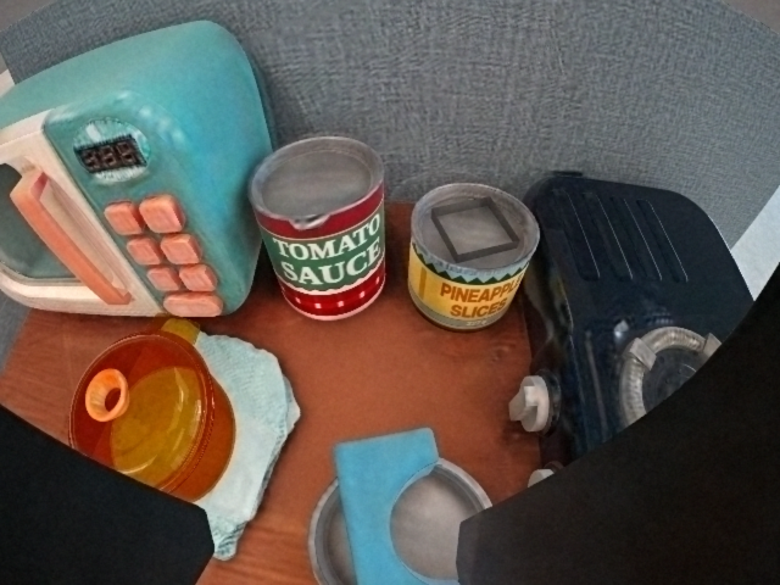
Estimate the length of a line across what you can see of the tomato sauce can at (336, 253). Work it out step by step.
Real span ~ 6.2 cm
Edge pixels: (273, 267), (384, 243)
Apparent span = sqrt((384 - 273)**2 + (267 - 243)**2) = 114 px
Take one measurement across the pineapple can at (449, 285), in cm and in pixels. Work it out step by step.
Real span ~ 6.1 cm
Edge pixels: (408, 276), (512, 299)
Apparent span = sqrt((512 - 408)**2 + (299 - 276)**2) = 107 px
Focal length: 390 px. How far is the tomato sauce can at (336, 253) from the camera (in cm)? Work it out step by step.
Depth = focal length * real span / apparent span = 390 * 6.2 / 114 = 21.2 cm
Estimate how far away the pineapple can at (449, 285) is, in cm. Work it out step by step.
Depth = focal length * real span / apparent span = 390 * 6.1 / 107 = 22.2 cm
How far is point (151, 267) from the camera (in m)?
0.179
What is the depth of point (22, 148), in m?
0.108
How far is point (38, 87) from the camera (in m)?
0.133
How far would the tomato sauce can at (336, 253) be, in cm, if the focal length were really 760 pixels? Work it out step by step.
Depth = focal length * real span / apparent span = 760 * 6.2 / 114 = 41.3 cm
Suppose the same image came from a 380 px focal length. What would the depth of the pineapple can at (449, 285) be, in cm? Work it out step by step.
Depth = focal length * real span / apparent span = 380 * 6.1 / 107 = 21.7 cm
